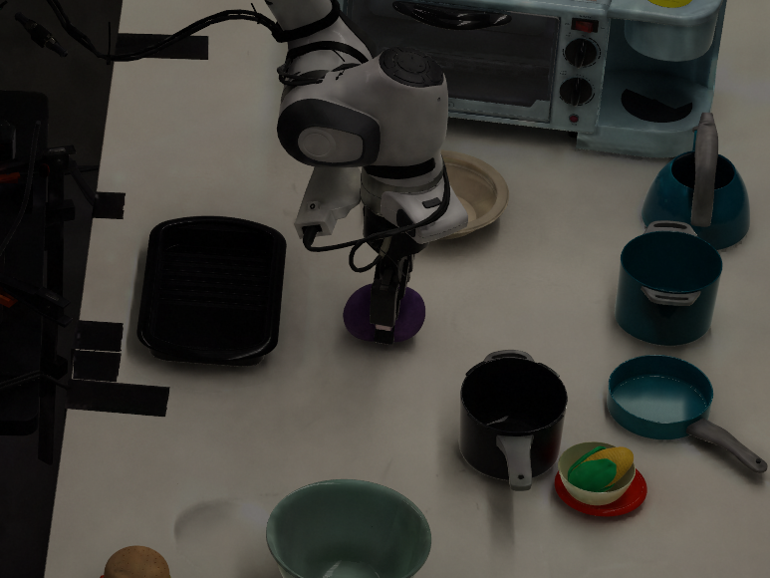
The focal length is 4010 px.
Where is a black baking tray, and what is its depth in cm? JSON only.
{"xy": [226, 320], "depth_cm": 443.9}
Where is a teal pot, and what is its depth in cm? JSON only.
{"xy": [674, 276], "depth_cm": 450.7}
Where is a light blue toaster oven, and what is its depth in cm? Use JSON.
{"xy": [647, 68], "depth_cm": 477.8}
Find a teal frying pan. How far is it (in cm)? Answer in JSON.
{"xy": [647, 411], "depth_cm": 434.8}
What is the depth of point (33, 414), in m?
4.29
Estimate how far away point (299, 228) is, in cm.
428.0
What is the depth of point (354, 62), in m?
4.27
